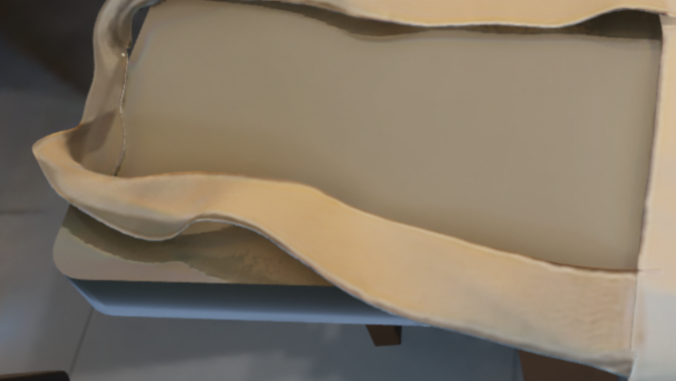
* **how much farther point 107,124 is than point 542,315:** 0.080 meters.
* **point 107,124 distance from point 636,291:** 0.181 meters.
* **nearest to cam (point 144,355|point 100,154):** Point 100,154.
* **camera depth of point 650,242:** 0.244 meters.
* **point 636,291 camera range:** 0.237 meters.
* **d(point 231,375, point 542,315):** 0.992 meters.
* **distance from camera to point 231,375:** 1.196 meters.
* **3D distance between point 144,355 and point 650,242:** 1.076 meters.
